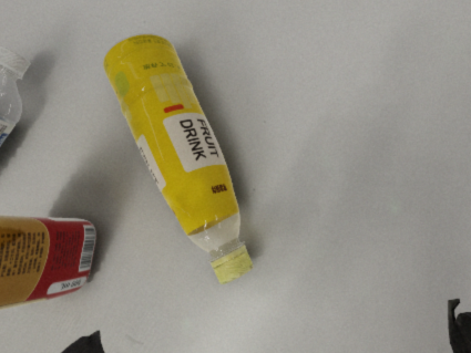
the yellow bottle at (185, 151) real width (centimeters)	6
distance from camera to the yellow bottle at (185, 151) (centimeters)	24
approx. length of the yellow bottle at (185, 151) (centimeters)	20
